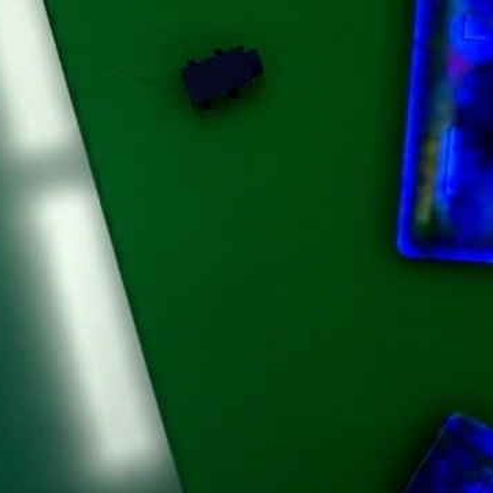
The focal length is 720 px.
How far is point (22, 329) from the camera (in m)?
0.121
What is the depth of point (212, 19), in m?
0.122
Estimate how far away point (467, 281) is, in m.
0.123
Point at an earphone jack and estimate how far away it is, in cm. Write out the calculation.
Location: (211, 78)
Edge pixels: (186, 90), (261, 61)
Size in pixels = √((261 − 186)² + (90 − 61)²) = 80 px
True size ≈ 1.3 cm
Distance = focal length × true size / size in pixels = 720 × 1.3 / 80 = 11.7 cm
